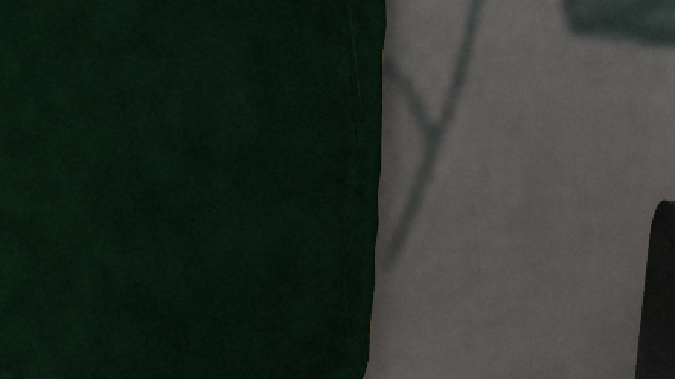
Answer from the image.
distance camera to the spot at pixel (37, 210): 0.232 m.
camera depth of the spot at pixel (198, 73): 0.228 m.
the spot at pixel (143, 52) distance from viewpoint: 0.227 m.
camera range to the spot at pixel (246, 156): 0.232 m.
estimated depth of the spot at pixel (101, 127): 0.229 m.
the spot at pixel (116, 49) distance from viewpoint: 0.226 m.
